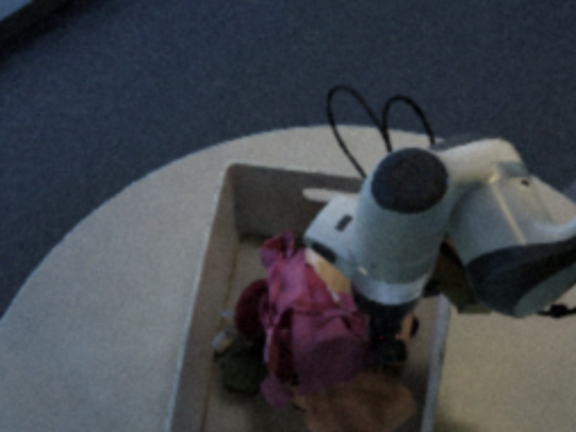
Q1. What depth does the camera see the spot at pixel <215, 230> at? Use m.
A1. 1.88

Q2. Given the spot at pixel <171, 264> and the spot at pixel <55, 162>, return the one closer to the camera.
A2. spot at pixel <171, 264>

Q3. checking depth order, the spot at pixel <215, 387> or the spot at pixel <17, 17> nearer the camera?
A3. spot at pixel <215, 387>

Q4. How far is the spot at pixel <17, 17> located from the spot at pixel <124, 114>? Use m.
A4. 0.33

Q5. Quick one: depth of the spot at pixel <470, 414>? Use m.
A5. 1.91

